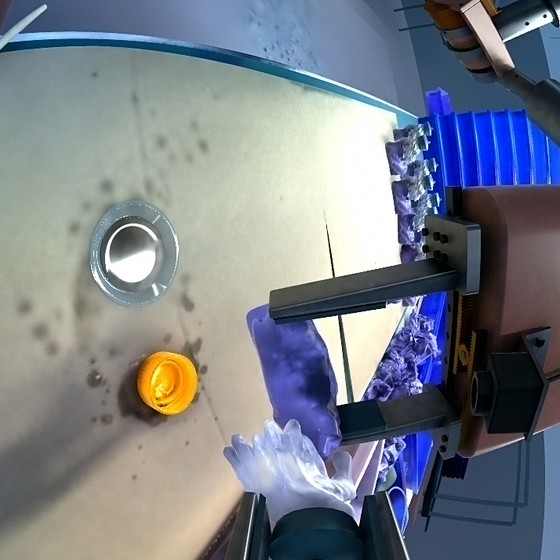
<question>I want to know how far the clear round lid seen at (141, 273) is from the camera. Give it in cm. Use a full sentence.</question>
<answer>From the viewpoint of this photo, the clear round lid seen at (141, 273) is 15.4 cm away.</answer>
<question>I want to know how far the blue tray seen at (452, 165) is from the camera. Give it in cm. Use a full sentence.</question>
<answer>From the viewpoint of this photo, the blue tray seen at (452, 165) is 82.0 cm away.</answer>
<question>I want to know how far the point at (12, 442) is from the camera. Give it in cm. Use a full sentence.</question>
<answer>From the viewpoint of this photo, the point at (12, 442) is 9.4 cm away.</answer>
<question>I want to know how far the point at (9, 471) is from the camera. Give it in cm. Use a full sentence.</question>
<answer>From the viewpoint of this photo, the point at (9, 471) is 8.9 cm away.</answer>
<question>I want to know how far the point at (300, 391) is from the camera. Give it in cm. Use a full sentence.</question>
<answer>From the viewpoint of this photo, the point at (300, 391) is 12.5 cm away.</answer>
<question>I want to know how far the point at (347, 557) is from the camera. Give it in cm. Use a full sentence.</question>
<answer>From the viewpoint of this photo, the point at (347, 557) is 6.7 cm away.</answer>
